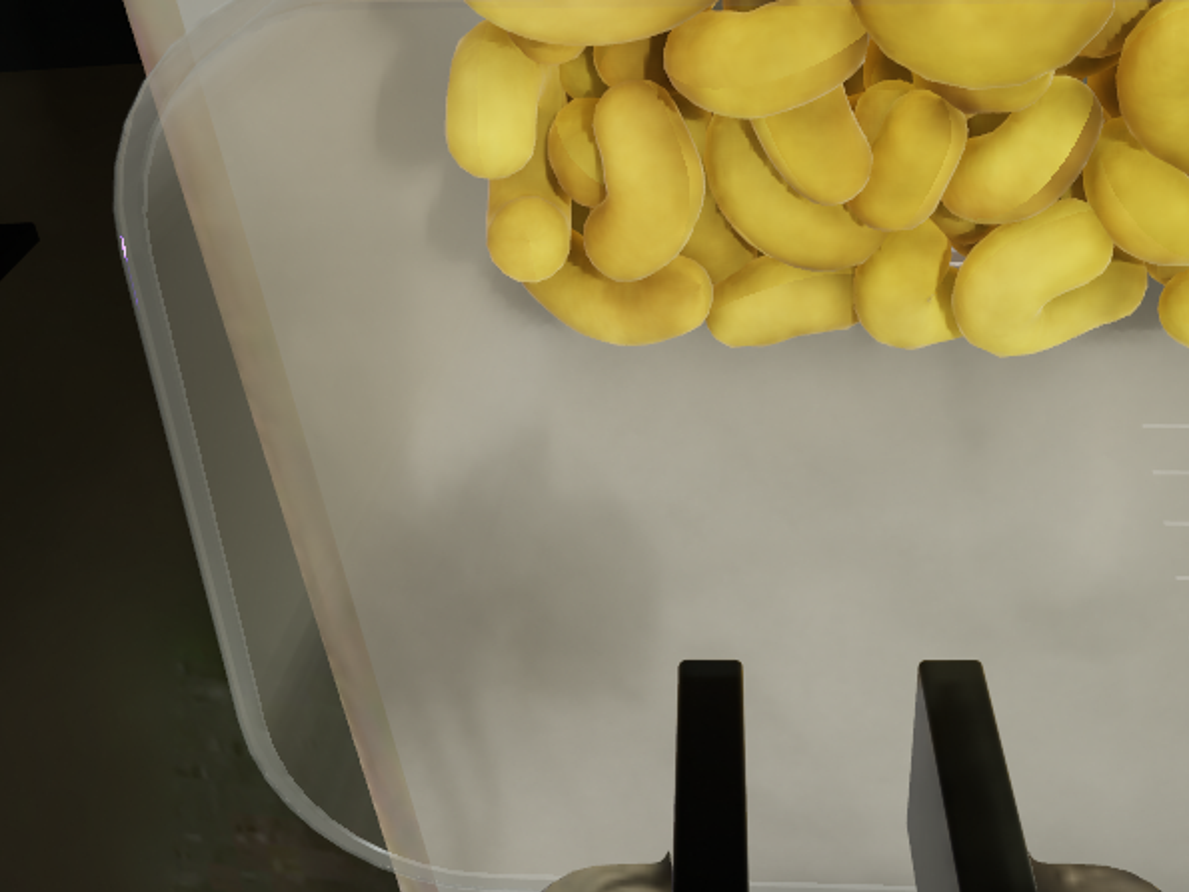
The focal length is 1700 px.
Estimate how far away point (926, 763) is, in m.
0.16
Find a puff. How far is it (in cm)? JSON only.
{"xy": [660, 219], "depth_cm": 25.1}
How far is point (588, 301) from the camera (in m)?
0.27
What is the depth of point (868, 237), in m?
0.27
